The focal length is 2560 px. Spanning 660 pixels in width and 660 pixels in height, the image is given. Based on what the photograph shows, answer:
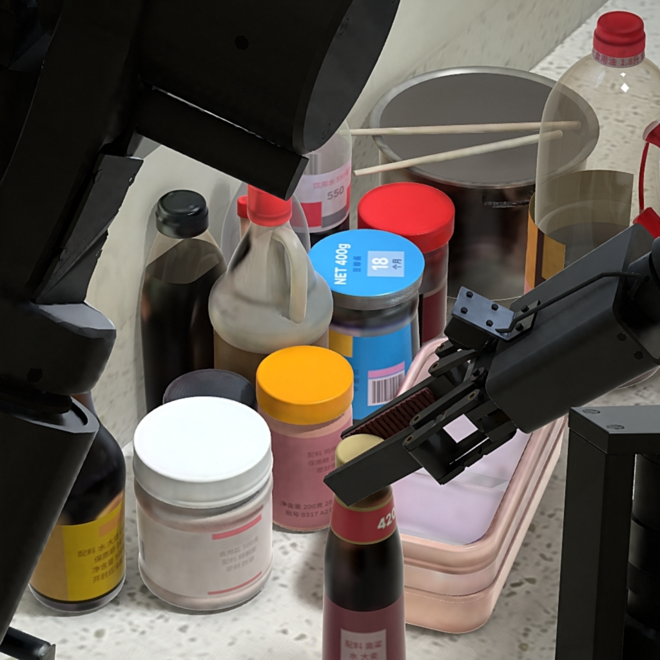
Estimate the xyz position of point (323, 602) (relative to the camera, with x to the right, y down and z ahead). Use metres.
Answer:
(-0.004, 0.169, 1.579)

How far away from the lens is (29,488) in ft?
2.132

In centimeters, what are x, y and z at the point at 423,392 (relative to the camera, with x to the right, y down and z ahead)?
(5.5, 3.7, 149.9)

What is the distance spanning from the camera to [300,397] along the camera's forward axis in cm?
171.6

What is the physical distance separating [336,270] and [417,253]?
0.062 m

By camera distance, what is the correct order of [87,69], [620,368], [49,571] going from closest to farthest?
[87,69] → [620,368] → [49,571]

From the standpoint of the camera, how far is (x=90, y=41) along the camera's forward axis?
635mm

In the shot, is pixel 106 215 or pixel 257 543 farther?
pixel 257 543

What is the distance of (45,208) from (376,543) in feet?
2.965

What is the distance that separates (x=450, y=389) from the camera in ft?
4.912

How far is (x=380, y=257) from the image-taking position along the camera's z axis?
1841mm

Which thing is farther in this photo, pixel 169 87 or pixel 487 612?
pixel 487 612

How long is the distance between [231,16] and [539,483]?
1.175 metres

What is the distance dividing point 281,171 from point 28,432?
92 mm

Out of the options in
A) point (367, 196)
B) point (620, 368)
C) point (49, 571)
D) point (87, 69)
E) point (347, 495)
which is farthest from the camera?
point (367, 196)

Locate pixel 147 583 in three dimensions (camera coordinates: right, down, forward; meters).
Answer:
(-0.123, 0.171, 1.722)

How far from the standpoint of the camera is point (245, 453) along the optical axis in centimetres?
166.8

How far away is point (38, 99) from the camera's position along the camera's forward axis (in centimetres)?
64.3

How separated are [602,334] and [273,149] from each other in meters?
0.739

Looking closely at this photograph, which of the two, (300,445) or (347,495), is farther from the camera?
(300,445)

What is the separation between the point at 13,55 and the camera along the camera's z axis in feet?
2.199

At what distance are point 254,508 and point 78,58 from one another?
3.468 feet

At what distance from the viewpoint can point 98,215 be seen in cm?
66.1
